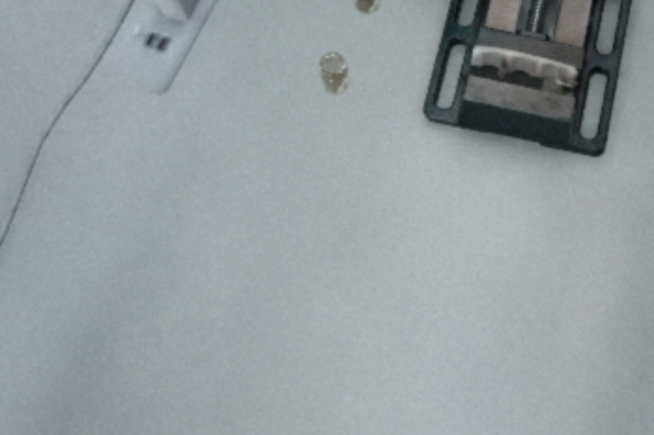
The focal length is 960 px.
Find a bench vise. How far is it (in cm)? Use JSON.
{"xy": [497, 66], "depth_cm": 69.4}
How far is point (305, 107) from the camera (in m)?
0.711
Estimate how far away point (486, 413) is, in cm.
62.9
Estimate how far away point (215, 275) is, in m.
0.662
